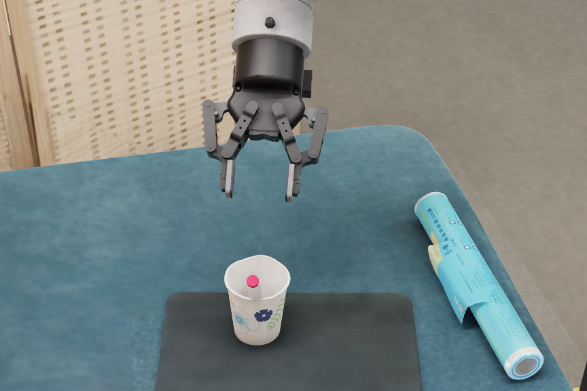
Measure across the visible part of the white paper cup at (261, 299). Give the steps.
Physical size ≈ 10.0 cm
Edges: (252, 256), (270, 342)
Size in the image = sqrt((270 - 252)^2 + (342 - 256)^2) = 88 px
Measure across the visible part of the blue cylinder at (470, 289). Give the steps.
Physical size ≈ 6.2 cm
Edges: (449, 302), (493, 276)
Size in the image = sqrt((493 - 449)^2 + (302 - 276)^2) = 51 px
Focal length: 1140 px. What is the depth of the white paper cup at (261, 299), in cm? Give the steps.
Depth = focal length * physical size / size in the image = 1140 * 10.0 / 88 = 129.5 cm
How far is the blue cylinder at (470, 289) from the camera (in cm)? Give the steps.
Depth = focal length * physical size / size in the image = 1140 * 6.2 / 51 = 138.6 cm
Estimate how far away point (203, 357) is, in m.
1.29
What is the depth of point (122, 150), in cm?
186.0
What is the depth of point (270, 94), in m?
1.24
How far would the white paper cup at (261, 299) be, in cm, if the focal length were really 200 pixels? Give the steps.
Depth = focal length * physical size / size in the image = 200 * 10.0 / 88 = 22.7 cm
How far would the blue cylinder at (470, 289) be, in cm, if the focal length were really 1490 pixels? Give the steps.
Depth = focal length * physical size / size in the image = 1490 * 6.2 / 51 = 181.1 cm
